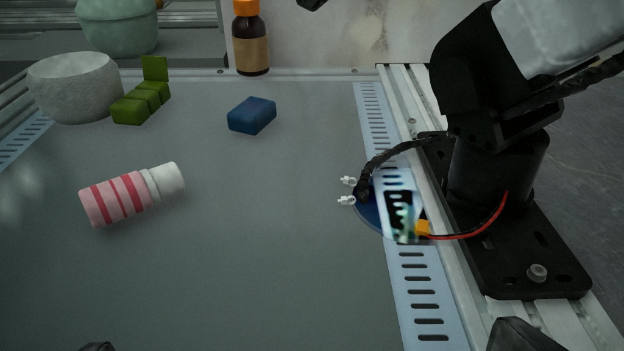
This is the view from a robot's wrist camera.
distance from camera to the white container at pixel x=61, y=77 ... 401 mm
the spot at x=529, y=153 range from camera ... 272 mm
camera depth of the striped bottle at pixel x=131, y=187 ... 299 mm
the syrup bottle at pixel x=257, y=52 distance to camera ... 521 mm
camera range to the spot at x=125, y=16 ... 561 mm
measured depth of the spot at x=450, y=66 ... 256 mm
depth of the spot at x=551, y=128 ... 441 mm
more distant: the spot at x=159, y=52 or the spot at x=526, y=275 ... the spot at x=159, y=52
